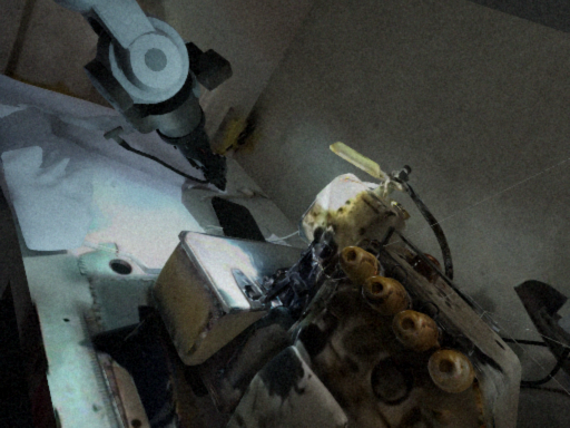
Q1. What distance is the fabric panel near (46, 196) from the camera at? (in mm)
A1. 424

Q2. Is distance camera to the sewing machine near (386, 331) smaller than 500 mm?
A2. Yes

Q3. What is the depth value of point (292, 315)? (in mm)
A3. 345

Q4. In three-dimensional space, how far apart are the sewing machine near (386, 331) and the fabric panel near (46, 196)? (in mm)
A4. 379

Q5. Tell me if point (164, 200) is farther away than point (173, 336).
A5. Yes

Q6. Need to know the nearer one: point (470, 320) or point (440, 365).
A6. point (440, 365)

